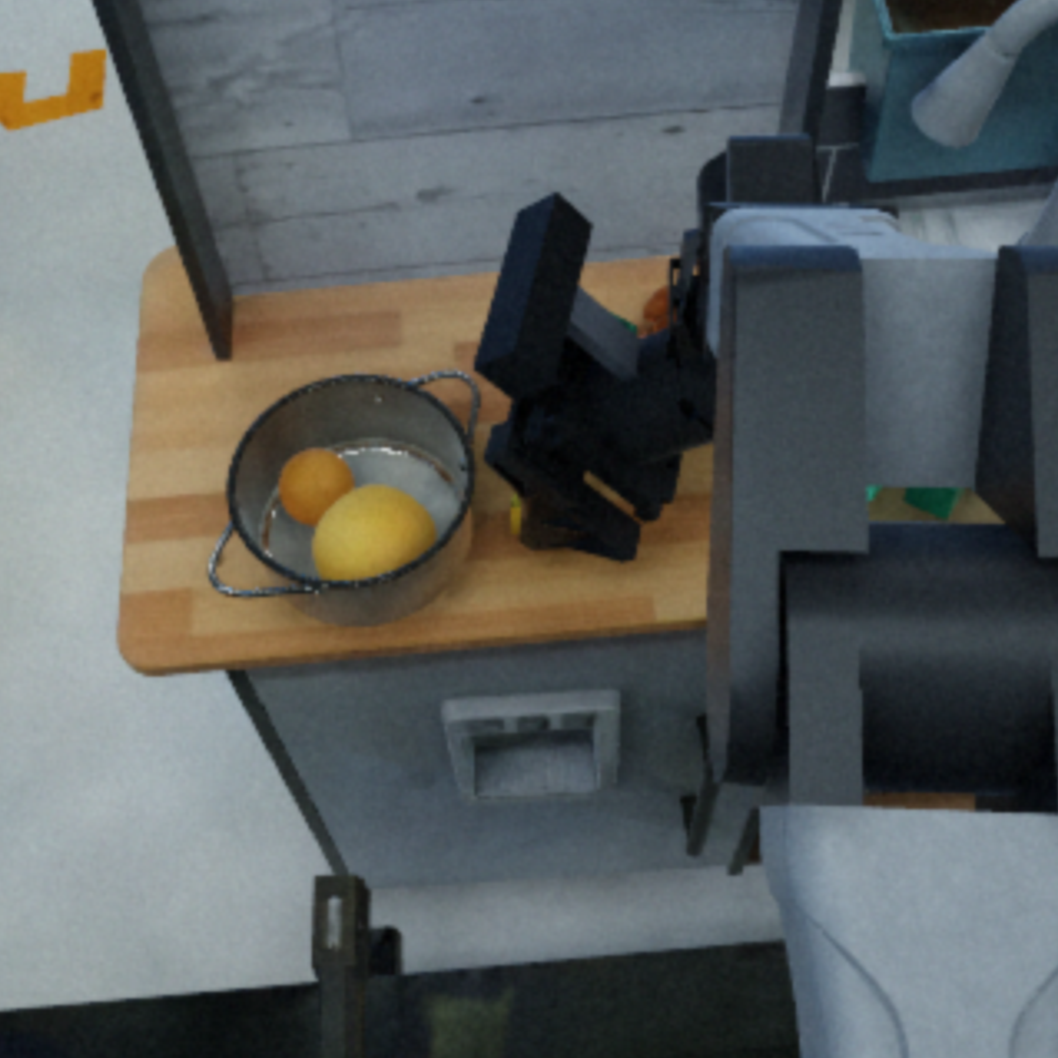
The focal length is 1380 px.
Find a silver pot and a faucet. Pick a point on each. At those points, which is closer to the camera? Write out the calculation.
Silver pot: pixel (383, 442), depth ≈ 79.4 cm
Faucet: pixel (999, 48), depth ≈ 67.5 cm
Comparison: 67.5 < 79.4
Closer: faucet
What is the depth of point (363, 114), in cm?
74.5
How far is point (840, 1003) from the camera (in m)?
0.281
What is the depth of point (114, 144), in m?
1.749
